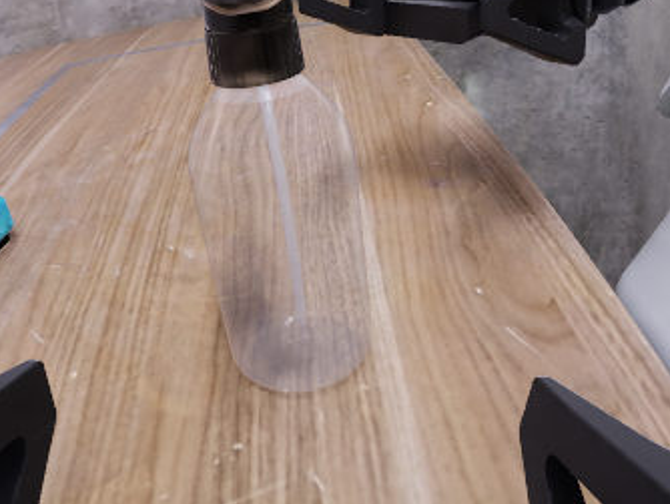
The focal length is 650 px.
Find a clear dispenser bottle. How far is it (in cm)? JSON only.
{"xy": [271, 183], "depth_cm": 20.2}
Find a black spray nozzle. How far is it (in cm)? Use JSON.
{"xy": [263, 35], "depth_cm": 19.1}
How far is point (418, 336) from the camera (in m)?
0.28
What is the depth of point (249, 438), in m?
0.24
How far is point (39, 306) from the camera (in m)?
0.33
